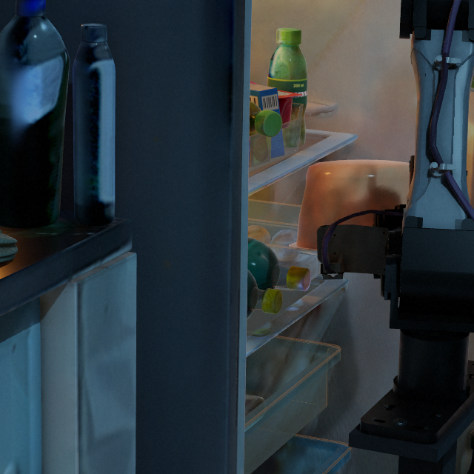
The width across the slim bottle located at [98, 120] works out to 4 cm.
A straight line from the slim bottle located at [98, 120] to the dark bottle located at [15, 174] would be 9 cm long.
In real life, the slim bottle located at [98, 120] is about 18 cm long.
